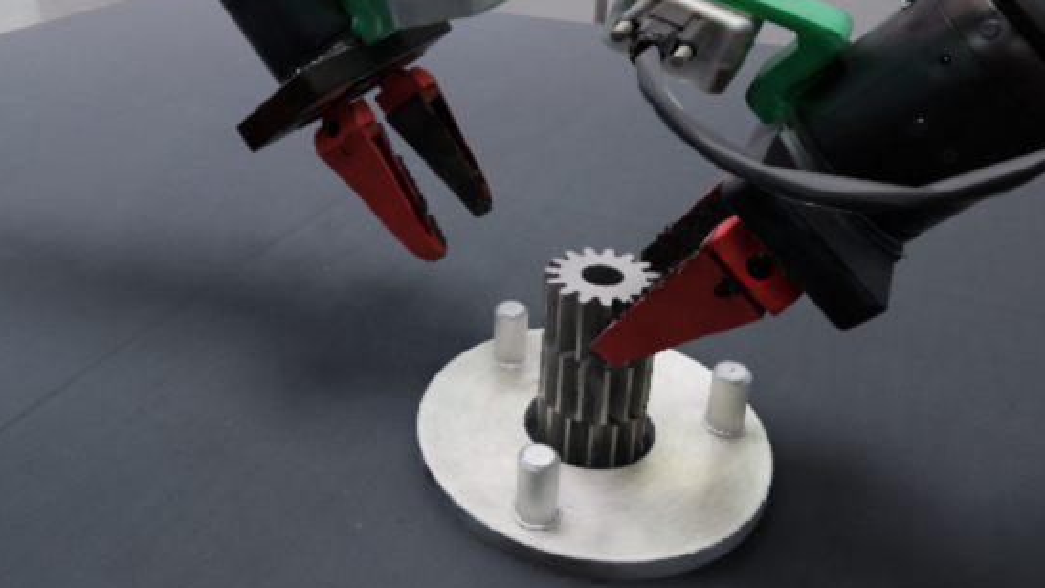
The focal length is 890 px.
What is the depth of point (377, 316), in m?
0.445
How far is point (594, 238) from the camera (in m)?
0.518
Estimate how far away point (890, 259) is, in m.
0.256
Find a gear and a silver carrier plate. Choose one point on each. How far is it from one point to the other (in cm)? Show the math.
Gear: at (584, 385), depth ≈ 32.5 cm
Silver carrier plate: at (577, 529), depth ≈ 30.7 cm
Offset across the image ≈ 4.5 cm
Depth offset = 32.5 − 30.7 = 1.8 cm
Distance = √(offset across the image² + depth offset²) = √(4.5² + 1.8²) = 4.8 cm
